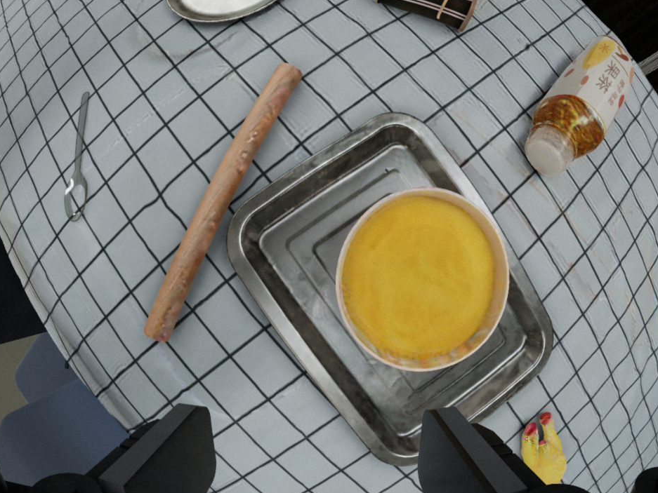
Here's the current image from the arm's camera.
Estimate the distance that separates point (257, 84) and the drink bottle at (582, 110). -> The distance separating point (257, 84) and the drink bottle at (582, 110) is roughly 274 mm.
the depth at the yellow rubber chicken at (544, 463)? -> The yellow rubber chicken at (544, 463) lies at roughly 236 mm from the camera.
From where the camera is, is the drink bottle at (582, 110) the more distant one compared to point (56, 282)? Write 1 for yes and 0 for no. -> 0
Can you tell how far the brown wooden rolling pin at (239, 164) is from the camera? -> From where the picture was taken, the brown wooden rolling pin at (239, 164) is about 238 mm away.
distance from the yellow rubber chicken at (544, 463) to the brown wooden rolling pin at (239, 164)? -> The real-world distance between the yellow rubber chicken at (544, 463) and the brown wooden rolling pin at (239, 164) is approximately 383 mm.
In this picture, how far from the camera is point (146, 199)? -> The camera is separated from point (146, 199) by 259 mm.
